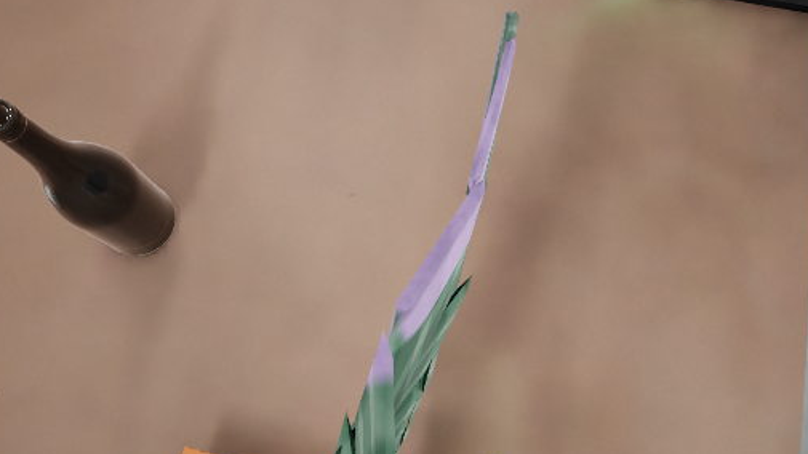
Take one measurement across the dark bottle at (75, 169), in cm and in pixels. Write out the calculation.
Real span ≈ 7.1 cm
Edges: (54, 207), (91, 142)
Span in the image = √((91 - 54)² + (207 - 142)²) = 75 px
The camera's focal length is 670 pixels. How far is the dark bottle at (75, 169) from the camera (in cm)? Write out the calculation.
Distance from the camera = focal length · real span / span in the image = 670 · 7.1 / 75 = 63.4 cm
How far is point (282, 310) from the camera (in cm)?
77.6
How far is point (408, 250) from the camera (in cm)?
79.4
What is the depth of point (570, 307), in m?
0.78
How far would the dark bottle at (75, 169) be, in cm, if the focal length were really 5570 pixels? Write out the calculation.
Distance from the camera = focal length · real span / span in the image = 5570 · 7.1 / 75 = 527.3 cm
